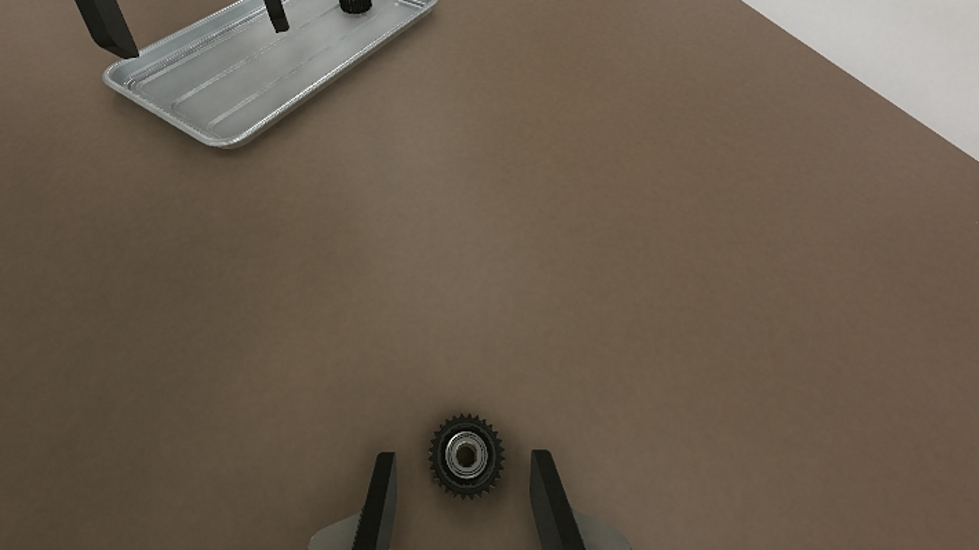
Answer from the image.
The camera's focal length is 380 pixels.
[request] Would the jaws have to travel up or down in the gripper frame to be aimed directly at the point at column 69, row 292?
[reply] In the gripper's frame, the vertical direction toward the point at column 69, row 292 is up.
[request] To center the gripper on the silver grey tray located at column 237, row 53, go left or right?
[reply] I'm going with left.
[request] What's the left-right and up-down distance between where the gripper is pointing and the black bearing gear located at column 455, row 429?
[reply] 0.003 meters left and 0.009 meters up, then it's aligned.
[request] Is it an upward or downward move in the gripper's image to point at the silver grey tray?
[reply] It has to go up to point at the silver grey tray.
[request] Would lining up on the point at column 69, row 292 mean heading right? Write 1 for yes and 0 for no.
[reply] 0
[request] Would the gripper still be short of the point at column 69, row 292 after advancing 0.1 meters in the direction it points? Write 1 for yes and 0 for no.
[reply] 0
